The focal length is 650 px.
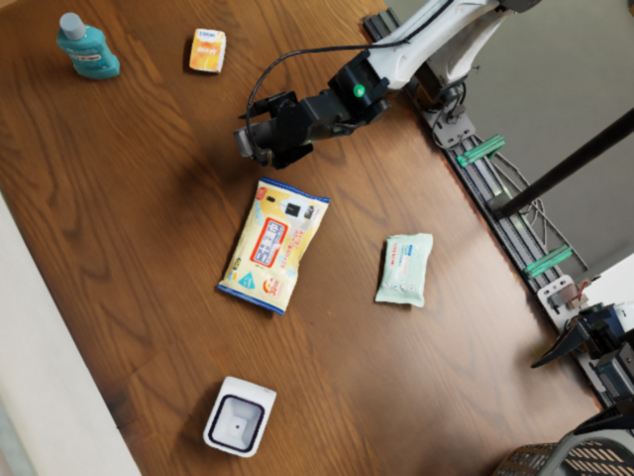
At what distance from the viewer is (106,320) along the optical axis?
113.5 cm

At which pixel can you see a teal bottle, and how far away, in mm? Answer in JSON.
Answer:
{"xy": [99, 65], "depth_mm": 1171}

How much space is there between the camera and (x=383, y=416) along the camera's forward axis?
1121mm

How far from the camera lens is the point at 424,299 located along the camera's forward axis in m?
1.164

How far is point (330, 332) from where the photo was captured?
45.11 inches

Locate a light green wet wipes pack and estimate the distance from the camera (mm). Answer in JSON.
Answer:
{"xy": [412, 254], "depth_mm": 1149}

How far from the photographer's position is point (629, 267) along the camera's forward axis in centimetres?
170.8

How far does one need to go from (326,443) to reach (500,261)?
17.60 inches

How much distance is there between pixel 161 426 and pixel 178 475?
8.4 cm

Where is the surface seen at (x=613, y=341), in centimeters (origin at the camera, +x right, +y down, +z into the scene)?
(33.8, 11.8, 74.3)

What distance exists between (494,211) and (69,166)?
0.771 metres

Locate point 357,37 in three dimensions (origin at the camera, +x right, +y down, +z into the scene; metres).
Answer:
(0.077, -0.387, 1.262)

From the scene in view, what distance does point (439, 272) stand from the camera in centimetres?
117.5

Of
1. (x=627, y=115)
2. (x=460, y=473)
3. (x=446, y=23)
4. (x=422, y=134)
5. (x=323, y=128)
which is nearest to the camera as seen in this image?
(x=627, y=115)

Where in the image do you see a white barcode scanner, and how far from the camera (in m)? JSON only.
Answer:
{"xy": [244, 422], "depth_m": 1.073}

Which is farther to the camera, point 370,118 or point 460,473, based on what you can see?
point 460,473

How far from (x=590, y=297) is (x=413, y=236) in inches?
30.02

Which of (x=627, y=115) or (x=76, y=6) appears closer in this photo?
(x=627, y=115)

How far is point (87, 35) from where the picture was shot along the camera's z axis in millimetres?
1093

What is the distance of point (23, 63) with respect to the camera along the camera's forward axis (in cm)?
122.3
